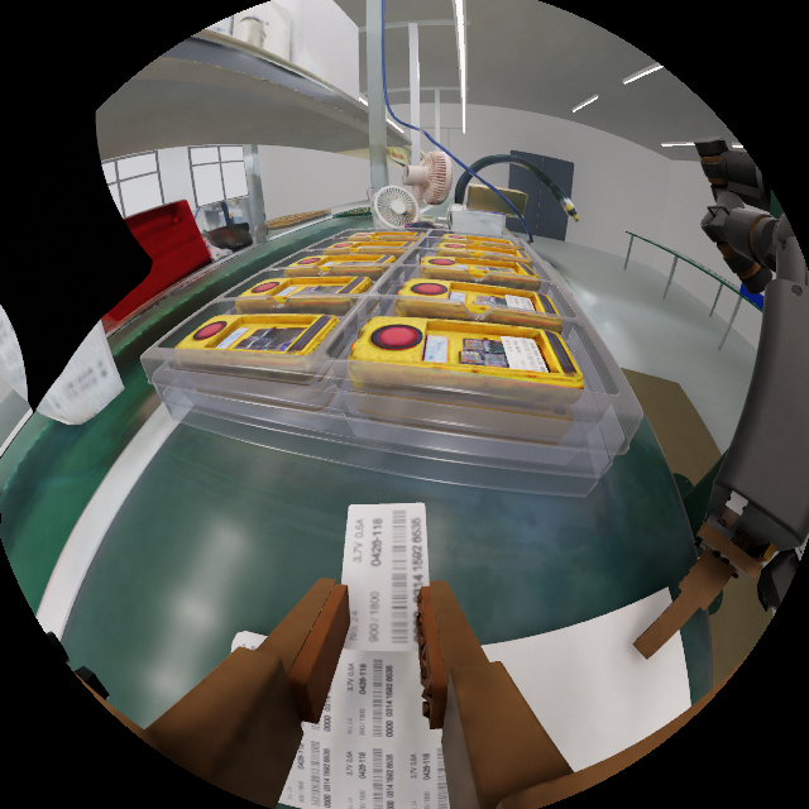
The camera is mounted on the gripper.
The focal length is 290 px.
What's the depth of the white label at <374, 680> in this frame? [mm]
Close to 87 mm.

Alignment to the white label at <374, 680>, two components please: lateral and vertical. [mm]
About 8 mm left and 67 mm down.

